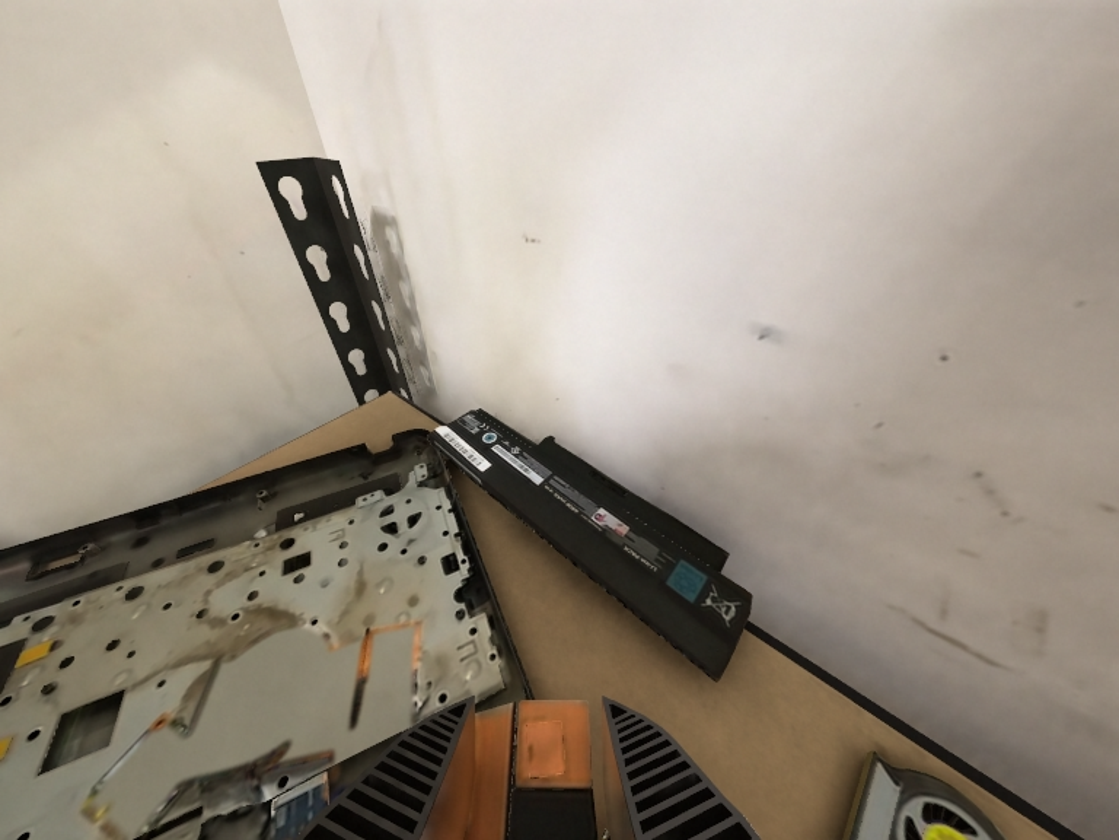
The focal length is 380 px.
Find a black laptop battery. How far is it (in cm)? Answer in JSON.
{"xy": [528, 477], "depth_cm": 22.8}
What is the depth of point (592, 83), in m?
0.139
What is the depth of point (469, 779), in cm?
10.0
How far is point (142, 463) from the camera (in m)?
0.268
